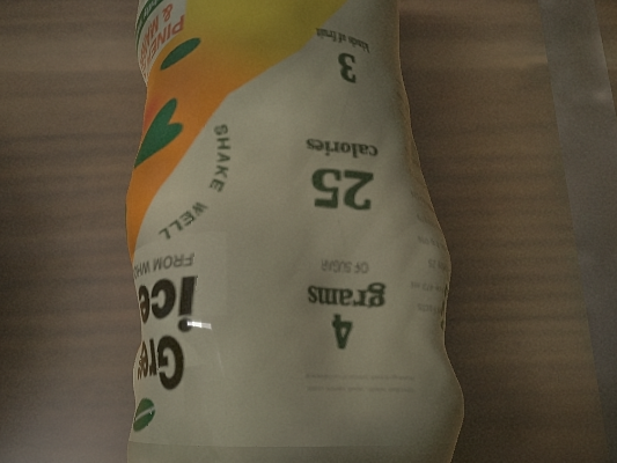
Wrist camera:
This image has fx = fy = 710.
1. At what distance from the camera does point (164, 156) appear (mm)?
138
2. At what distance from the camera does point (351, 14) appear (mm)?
155
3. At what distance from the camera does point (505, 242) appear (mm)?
199
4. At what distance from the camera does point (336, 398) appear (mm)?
126
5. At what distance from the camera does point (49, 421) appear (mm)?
183
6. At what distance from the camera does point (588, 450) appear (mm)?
179
